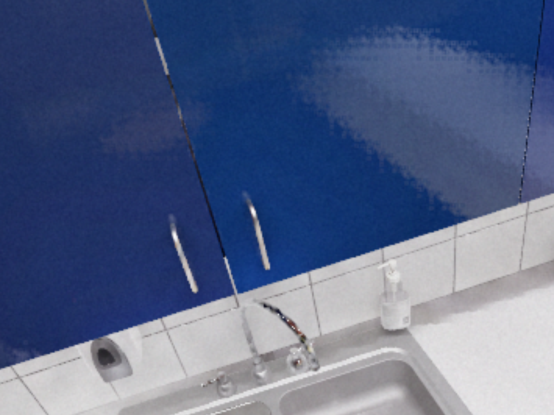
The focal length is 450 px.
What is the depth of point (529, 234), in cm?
123.6
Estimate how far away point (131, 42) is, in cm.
48.3
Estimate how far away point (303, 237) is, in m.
0.65
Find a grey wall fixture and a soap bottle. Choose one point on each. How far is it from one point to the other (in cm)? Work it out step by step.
Grey wall fixture: at (120, 368), depth ≈ 107.6 cm
Soap bottle: at (398, 314), depth ≈ 120.8 cm
Difference across the image ≈ 72.7 cm
Depth difference = 120.8 − 107.6 = 13.2 cm
Straight-line distance = √(difference across the image² + depth difference²) = √(72.7² + 13.2²) = 73.9 cm
